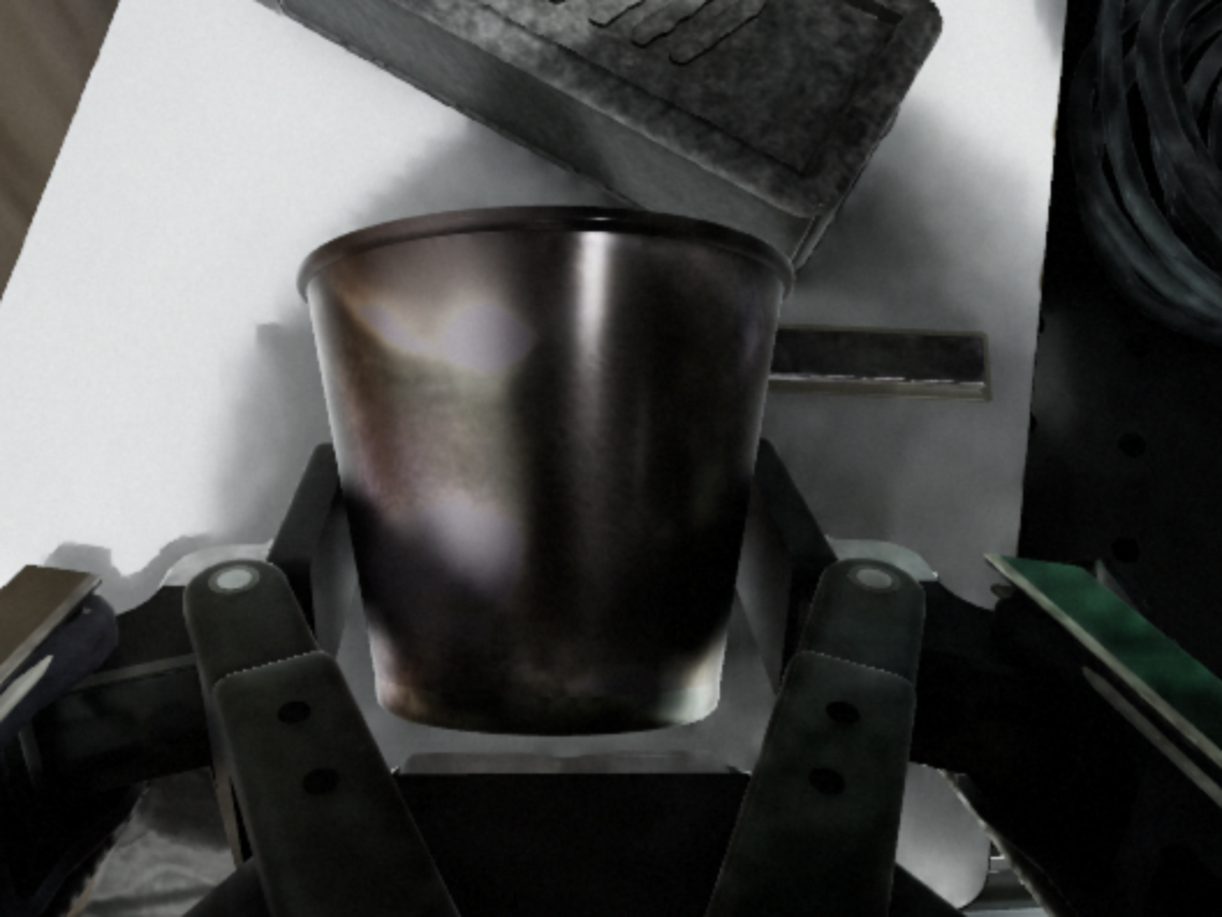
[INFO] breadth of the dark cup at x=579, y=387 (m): 0.055
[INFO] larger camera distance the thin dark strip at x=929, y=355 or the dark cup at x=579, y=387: thin dark strip
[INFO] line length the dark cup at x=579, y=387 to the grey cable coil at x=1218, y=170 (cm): 20.4
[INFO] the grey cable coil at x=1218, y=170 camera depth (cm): 23.1
